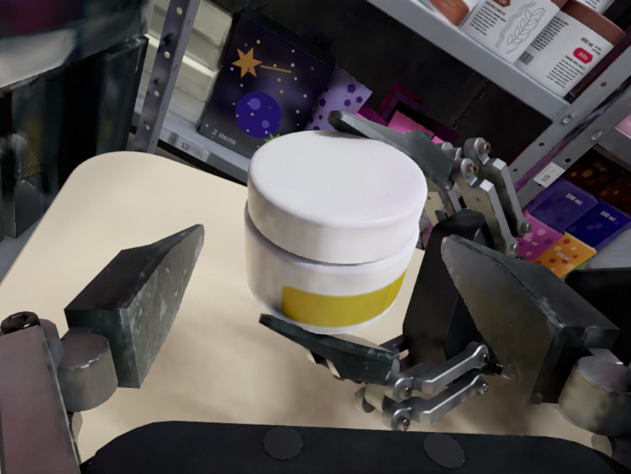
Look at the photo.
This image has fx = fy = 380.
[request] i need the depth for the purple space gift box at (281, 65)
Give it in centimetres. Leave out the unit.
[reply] 62.0
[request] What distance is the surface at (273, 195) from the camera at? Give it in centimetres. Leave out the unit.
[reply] 10.9
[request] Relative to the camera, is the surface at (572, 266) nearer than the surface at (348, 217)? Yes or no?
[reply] No.
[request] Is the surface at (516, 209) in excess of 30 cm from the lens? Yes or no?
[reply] No.
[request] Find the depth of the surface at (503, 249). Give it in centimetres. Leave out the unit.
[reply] 18.3
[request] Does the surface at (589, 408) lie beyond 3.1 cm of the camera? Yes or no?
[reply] Yes.
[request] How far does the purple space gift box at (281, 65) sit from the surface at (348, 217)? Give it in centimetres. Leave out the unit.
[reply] 58.8
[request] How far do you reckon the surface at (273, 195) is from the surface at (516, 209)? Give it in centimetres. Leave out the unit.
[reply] 13.0
